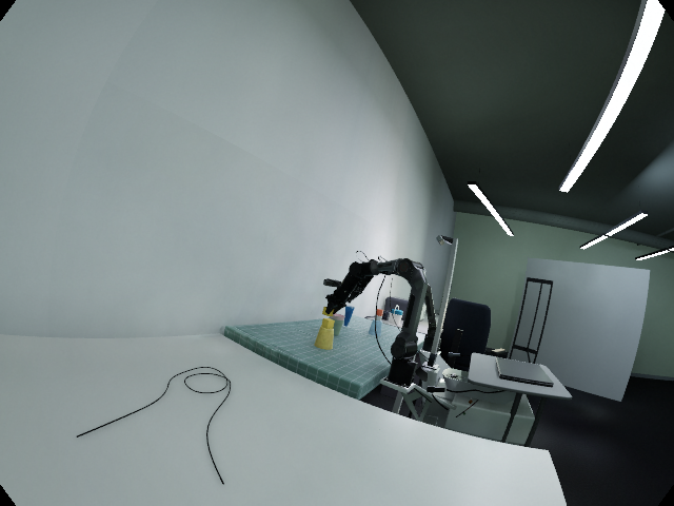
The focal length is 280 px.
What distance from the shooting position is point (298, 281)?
1.448 meters

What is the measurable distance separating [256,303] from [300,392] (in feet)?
1.903

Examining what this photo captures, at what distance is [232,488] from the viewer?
0.990ft

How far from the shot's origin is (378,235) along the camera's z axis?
223.2 cm

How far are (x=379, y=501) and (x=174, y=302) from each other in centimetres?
85.6

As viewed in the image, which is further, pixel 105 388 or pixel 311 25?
pixel 311 25

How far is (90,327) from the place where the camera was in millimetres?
590

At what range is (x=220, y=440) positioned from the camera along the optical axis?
0.416 metres

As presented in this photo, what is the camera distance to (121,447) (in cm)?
28.4

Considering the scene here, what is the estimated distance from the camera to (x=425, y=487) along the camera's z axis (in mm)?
373

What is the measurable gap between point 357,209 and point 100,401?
172.3cm

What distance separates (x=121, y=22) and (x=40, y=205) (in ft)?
1.906

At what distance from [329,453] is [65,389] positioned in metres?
0.562

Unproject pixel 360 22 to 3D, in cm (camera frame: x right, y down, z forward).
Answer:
(16.6, -161.7, 151.2)

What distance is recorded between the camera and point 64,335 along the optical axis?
0.515 meters

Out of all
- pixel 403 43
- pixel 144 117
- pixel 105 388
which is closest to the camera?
pixel 105 388

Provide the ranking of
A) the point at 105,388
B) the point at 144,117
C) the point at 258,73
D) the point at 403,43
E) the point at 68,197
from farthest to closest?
the point at 403,43 → the point at 258,73 → the point at 144,117 → the point at 68,197 → the point at 105,388

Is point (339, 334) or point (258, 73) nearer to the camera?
point (258, 73)

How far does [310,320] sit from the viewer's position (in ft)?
5.067

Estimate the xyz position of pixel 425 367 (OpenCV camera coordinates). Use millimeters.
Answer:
(388, 498, 1117)

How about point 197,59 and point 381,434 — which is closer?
point 381,434

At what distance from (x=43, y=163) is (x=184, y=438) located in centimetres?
74.5

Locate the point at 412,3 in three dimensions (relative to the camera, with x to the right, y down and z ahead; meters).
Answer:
(0.487, -1.611, 1.270)
